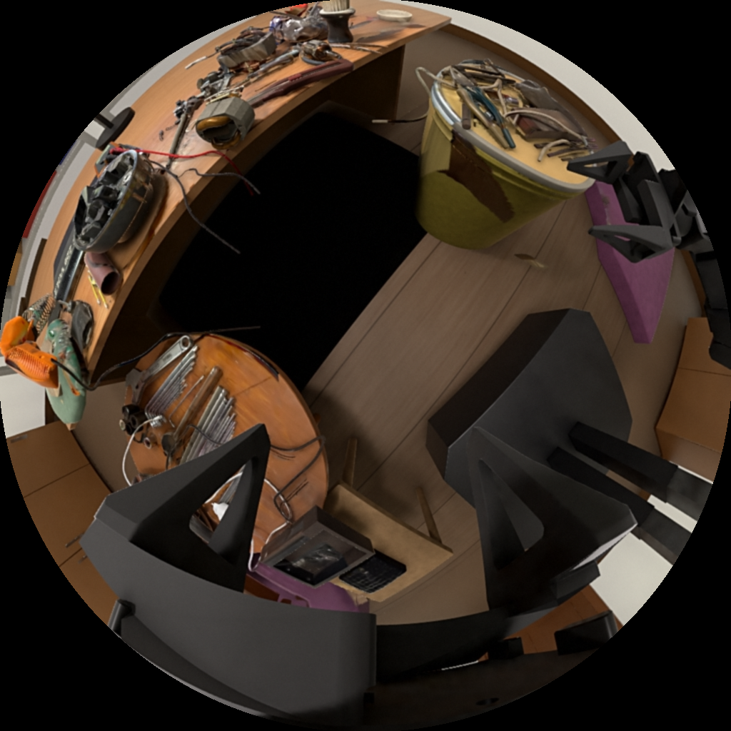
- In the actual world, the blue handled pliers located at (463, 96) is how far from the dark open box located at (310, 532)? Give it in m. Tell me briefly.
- Estimated: 0.774 m.
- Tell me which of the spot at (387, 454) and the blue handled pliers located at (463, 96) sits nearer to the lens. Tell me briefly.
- That's the blue handled pliers located at (463, 96).
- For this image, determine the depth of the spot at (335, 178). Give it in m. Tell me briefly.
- 0.695 m, roughly.
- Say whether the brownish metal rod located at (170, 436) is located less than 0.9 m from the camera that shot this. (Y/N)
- Y
